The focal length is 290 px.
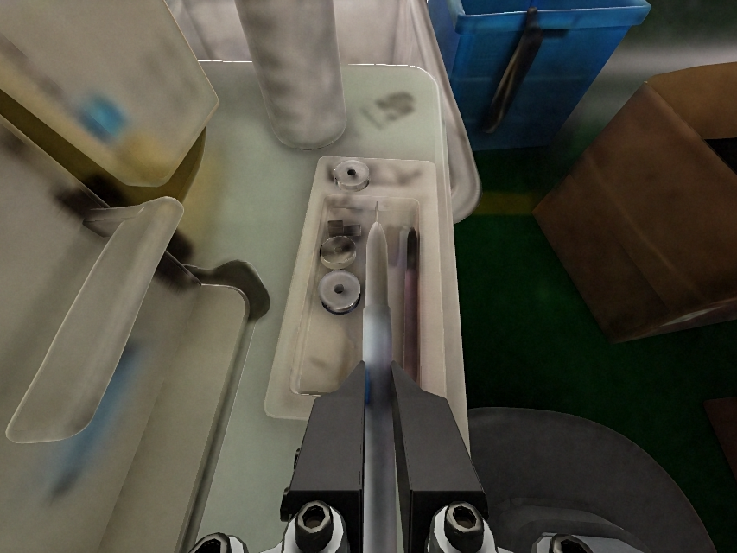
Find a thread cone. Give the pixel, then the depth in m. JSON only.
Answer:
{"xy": [295, 98], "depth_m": 0.195}

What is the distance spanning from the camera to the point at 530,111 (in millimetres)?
1142

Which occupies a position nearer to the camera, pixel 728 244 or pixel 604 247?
pixel 728 244

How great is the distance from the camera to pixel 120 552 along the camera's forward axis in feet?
0.40

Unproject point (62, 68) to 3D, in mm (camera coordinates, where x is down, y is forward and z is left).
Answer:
(-62, 89, 92)

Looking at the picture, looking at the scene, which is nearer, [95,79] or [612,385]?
[95,79]

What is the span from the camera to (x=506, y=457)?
53.3 cm

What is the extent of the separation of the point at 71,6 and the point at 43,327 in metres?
0.10

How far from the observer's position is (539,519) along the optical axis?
0.43 metres

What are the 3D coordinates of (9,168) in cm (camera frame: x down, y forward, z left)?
(-3.2, 8.8, 10.7)

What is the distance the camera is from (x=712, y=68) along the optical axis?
0.66 meters

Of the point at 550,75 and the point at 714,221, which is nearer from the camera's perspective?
the point at 714,221

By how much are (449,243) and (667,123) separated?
2.637ft

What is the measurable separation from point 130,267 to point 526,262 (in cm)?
113.4

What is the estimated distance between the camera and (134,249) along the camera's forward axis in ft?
0.32

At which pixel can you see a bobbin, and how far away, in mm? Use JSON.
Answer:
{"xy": [358, 174], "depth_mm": 211}

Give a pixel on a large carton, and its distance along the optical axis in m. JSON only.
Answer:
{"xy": [708, 243], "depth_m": 0.596}

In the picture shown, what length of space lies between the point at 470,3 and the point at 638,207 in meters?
1.31

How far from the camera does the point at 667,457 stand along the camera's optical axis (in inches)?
29.35

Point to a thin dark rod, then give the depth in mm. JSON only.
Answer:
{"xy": [409, 333], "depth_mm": 165}

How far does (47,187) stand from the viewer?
9.8cm
